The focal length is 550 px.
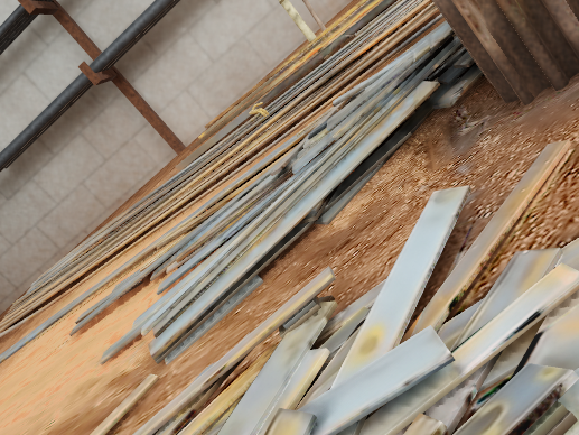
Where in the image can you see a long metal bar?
(296, 73)

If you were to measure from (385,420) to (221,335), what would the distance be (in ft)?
1.075

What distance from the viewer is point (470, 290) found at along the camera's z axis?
1.237 ft

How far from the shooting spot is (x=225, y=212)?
0.898 meters

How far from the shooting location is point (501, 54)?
545mm

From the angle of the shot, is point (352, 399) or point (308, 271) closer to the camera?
point (352, 399)

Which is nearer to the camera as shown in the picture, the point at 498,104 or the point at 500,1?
the point at 500,1

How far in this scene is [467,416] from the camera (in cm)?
28.9

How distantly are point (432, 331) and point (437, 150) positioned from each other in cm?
35.4

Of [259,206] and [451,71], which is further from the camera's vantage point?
[259,206]

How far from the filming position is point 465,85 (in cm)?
69.6

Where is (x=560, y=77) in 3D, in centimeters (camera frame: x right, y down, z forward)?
(25.4, -13.0, 53.2)

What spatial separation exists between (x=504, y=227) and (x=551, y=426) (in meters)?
0.191

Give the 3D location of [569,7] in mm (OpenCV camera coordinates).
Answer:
(245, -183, 501)

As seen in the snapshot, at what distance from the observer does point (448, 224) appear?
0.414 m

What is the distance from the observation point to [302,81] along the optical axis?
61.48 inches

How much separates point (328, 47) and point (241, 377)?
1.426 m

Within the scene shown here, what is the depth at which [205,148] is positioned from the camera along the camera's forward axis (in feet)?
5.914
